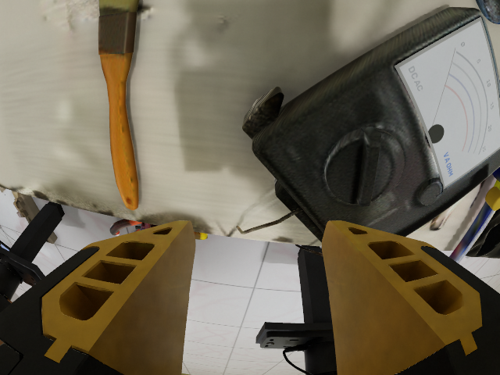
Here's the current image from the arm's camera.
Input: hmm, the analog multimeter near (386, 112)... left of my hand or right?
Output: right
Input: Along the approach vector, what's the offset from the TCP to the orange handled paint brush? (in millimeters) Number only.
Output: 66
Input: Please report the left/right offset of the surface at (308, 299) from the gripper. (in millimeters)
Output: right: 100
Input: Is the orange handled paint brush on the left or right of the gripper as seen in the photo?
Output: left
